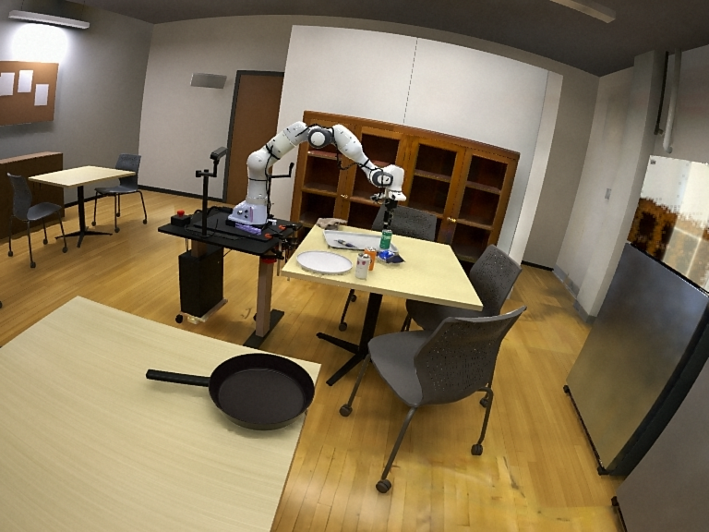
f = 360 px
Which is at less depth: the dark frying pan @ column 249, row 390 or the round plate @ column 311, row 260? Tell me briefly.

The dark frying pan, by the look of it.

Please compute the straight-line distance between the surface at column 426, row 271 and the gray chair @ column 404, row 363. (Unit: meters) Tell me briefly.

About 0.52 m.

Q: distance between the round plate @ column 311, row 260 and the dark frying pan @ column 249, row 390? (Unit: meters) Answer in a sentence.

It comes to 0.92 m.

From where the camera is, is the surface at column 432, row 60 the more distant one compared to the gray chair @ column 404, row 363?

Yes

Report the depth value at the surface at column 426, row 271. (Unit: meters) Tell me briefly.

Maybe 1.82 m.

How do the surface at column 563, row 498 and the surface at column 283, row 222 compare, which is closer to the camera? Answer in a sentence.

That would be the surface at column 563, row 498.

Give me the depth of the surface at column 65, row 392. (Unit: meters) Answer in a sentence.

Its depth is about 0.63 m.

